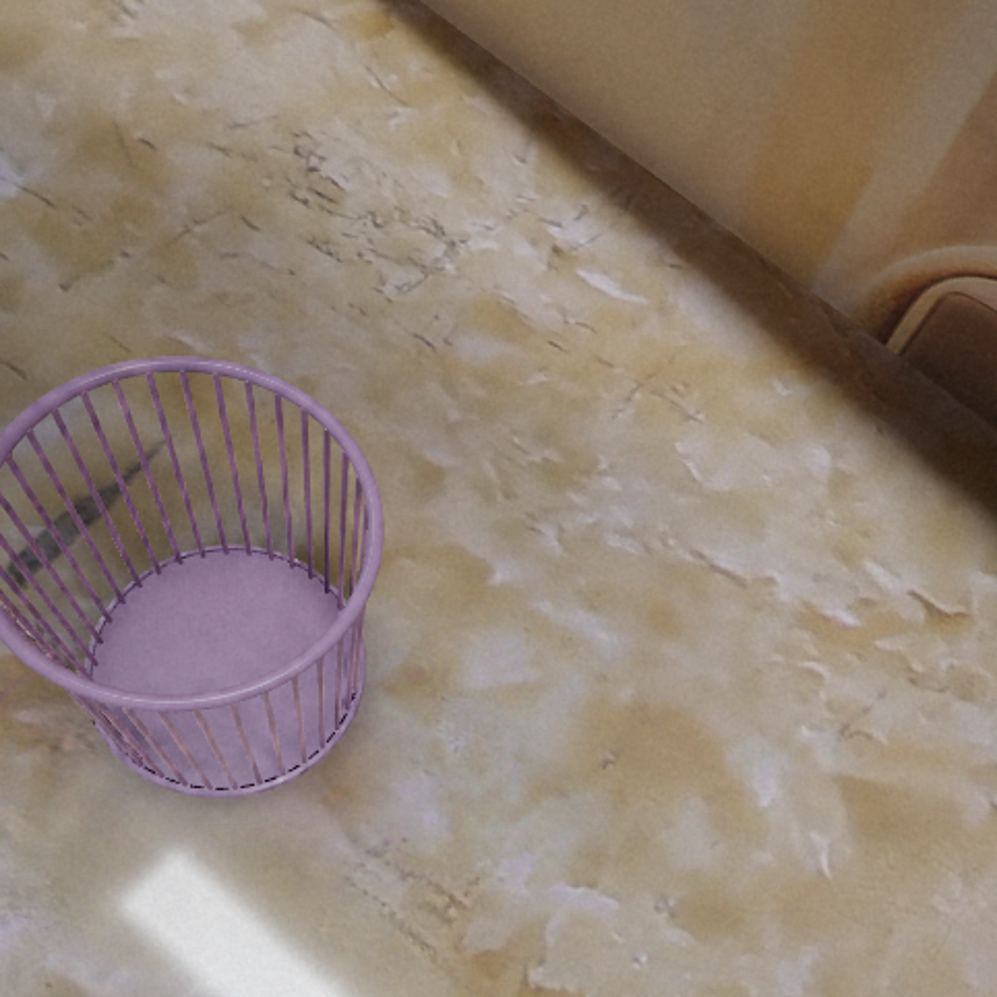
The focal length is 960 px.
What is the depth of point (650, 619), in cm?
32.4
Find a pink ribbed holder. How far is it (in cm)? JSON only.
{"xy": [257, 636], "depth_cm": 28.6}
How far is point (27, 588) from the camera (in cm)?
27.7
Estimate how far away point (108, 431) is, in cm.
30.0
